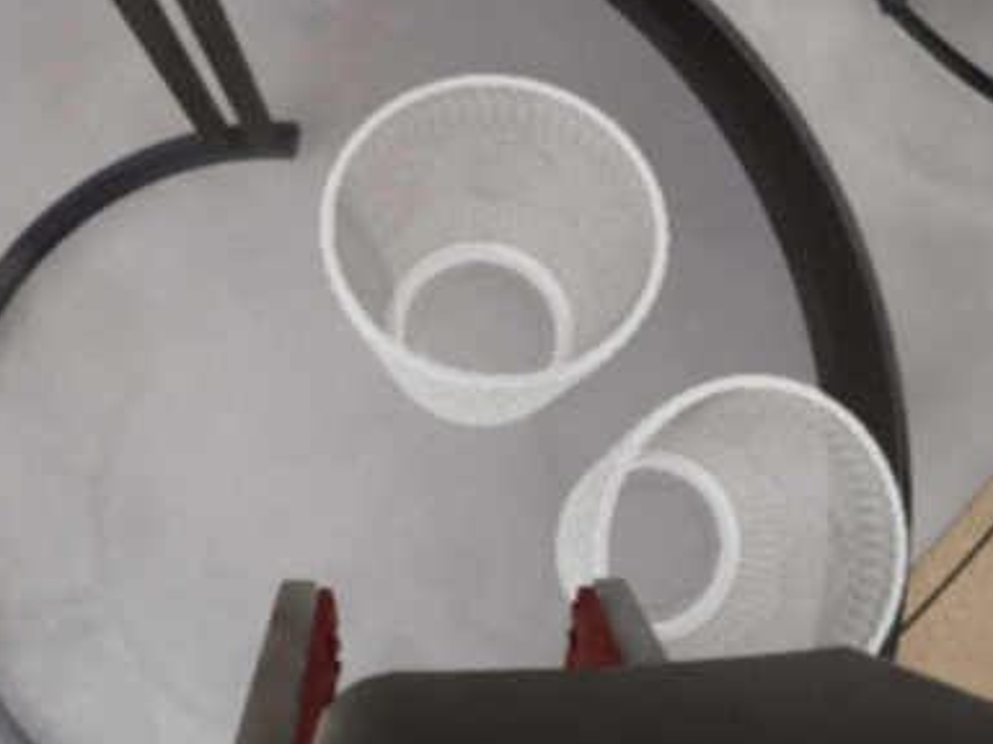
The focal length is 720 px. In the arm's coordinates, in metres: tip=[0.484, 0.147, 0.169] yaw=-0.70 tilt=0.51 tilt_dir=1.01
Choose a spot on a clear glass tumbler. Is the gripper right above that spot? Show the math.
Clear glass tumbler: pixel (513, 182)
Where the gripper would land: (451, 576)
Error right in the picture ≈ 0.019 m
Error up in the picture ≈ 0.117 m
Picture right, in the arm's axes = (cos(yaw), sin(yaw)) = (cos(-0.70), sin(-0.70)) = (0.765, -0.644)
Picture up, in the arm's axes = (-sin(yaw), cos(yaw)) = (0.644, 0.765)
Move = error right × picture right + error up × picture up = 0.019 × (0.765, -0.644) + 0.117 × (0.644, 0.765) = (0.090, 0.077) m
New position = tip + move = (0.484, 0.147) + (0.090, 0.077) = (0.574, 0.224) m
Length of the move = √(0.090² + 0.077²) = 0.118 m
Lined up (within 0.02 m)? 0.118 ≥ 0.02, so no
